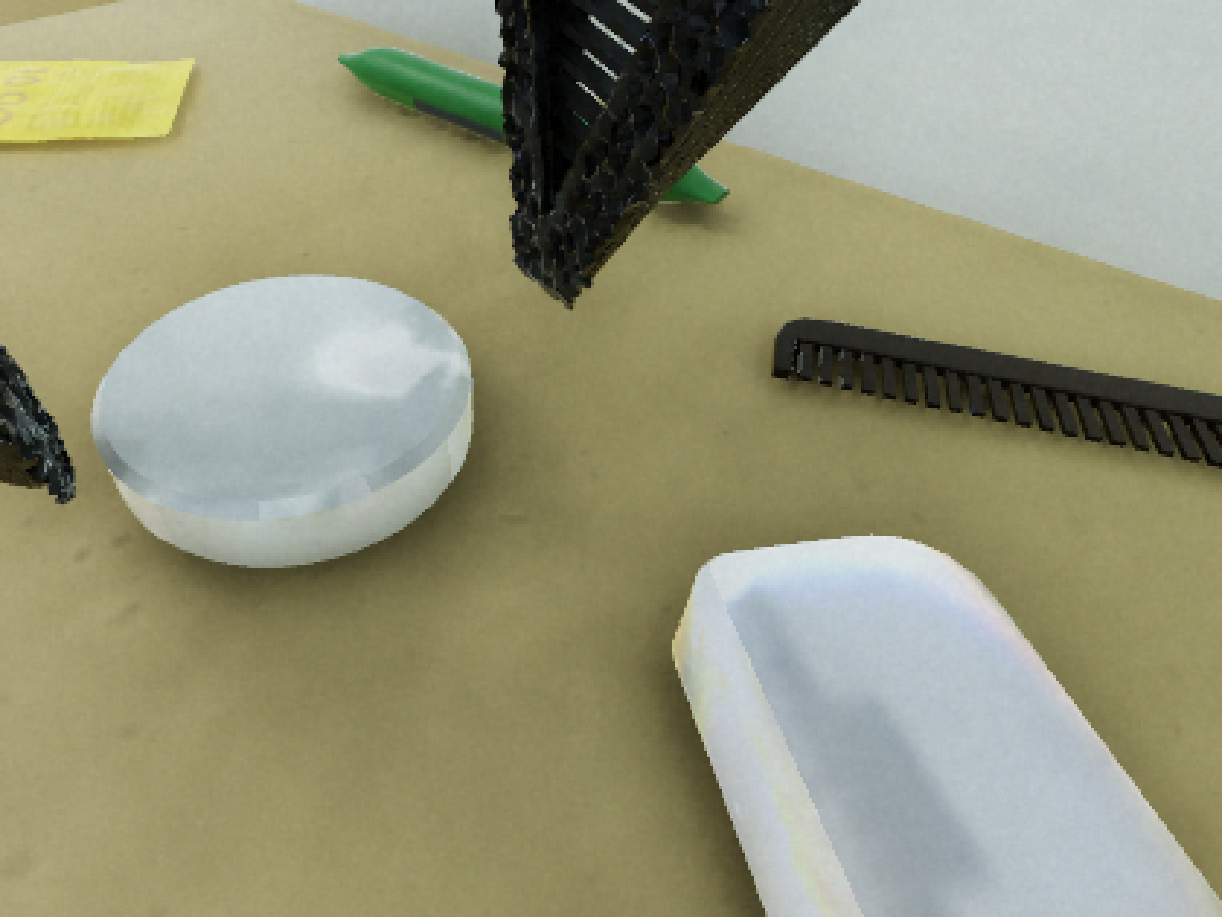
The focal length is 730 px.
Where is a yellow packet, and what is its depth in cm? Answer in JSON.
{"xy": [59, 97], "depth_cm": 23.5}
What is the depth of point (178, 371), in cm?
12.7
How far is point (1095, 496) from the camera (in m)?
0.135
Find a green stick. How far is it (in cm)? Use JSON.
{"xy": [469, 97], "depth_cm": 22.3}
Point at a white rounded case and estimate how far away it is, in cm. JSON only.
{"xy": [897, 793], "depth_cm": 7.2}
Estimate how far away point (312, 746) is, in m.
0.098
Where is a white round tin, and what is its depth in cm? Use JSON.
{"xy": [330, 403], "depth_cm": 12.2}
